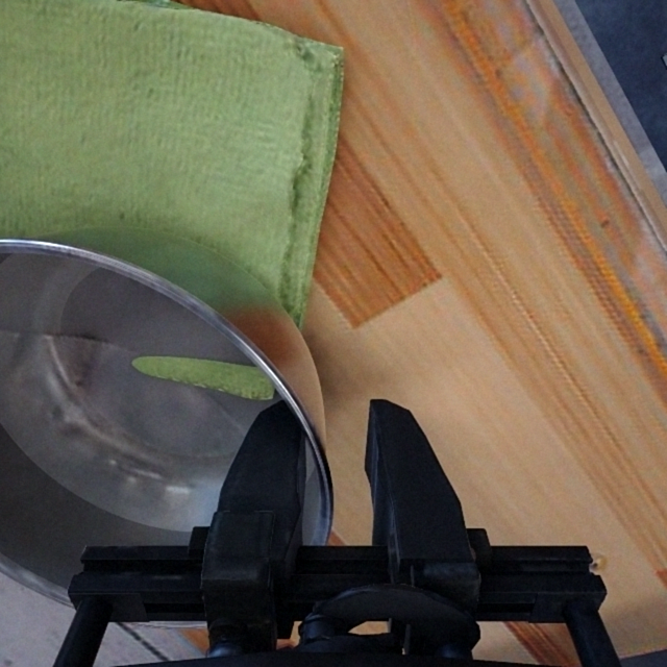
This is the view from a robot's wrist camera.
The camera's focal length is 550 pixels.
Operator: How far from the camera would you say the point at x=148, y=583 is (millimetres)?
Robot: Around 103 millimetres.
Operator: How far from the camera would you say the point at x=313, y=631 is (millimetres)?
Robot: Around 89 millimetres.
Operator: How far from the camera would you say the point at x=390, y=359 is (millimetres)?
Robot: Around 170 millimetres.
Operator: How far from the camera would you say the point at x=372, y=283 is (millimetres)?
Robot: Around 159 millimetres.
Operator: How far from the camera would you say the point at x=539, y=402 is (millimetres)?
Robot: Around 168 millimetres.
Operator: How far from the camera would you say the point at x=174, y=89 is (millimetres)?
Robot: Around 136 millimetres.
